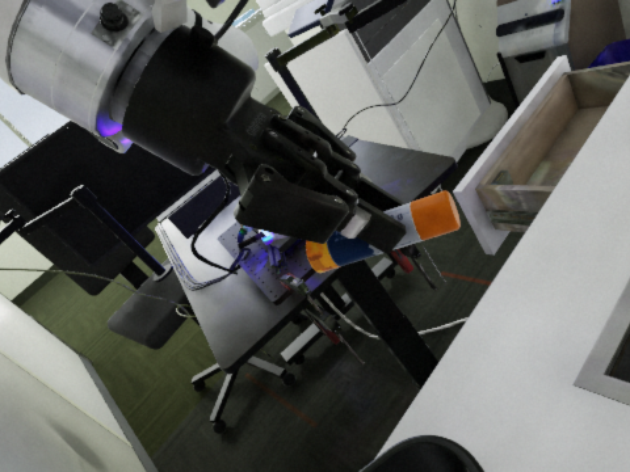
Depth reading at the point at (278, 349)? Answer in meters. Tell me briefly. Approximately 2.15 m.
How much distance separates the camera from the point at (587, 5)? Answer in meters. Tell me briefly. Close to 1.78 m.
Check whether the distance from the camera to the point at (13, 443) is below 0.5 m. Return a boolean. false
Which one's further back, the point at (64, 67) or the point at (343, 349)? Tell me briefly. My answer is the point at (343, 349).
What depth would a depth sensor at the camera report for the point at (103, 471)? Answer in meters. Tell me briefly. Its depth is about 1.48 m.
If I'm looking through this camera, how far away is the point at (474, 357)? Answer in meters. Tell me briefly. 0.47 m from the camera.
Compute the norm of the vector from the point at (278, 349) to the point at (474, 357). Answer in meters. Tell me briefly. That's roughly 1.75 m.
